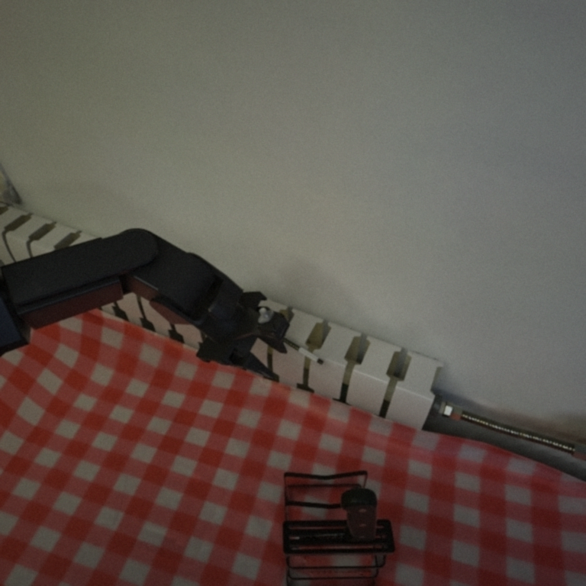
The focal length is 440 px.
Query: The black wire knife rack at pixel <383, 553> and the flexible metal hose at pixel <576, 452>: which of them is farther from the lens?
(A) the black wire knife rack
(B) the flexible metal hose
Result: B
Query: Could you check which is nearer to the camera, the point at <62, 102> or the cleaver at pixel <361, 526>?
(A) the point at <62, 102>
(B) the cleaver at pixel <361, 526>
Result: B
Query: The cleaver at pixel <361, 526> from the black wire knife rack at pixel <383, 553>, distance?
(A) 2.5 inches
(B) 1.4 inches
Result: A
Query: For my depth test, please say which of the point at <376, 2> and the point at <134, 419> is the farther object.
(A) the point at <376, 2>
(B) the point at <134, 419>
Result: B
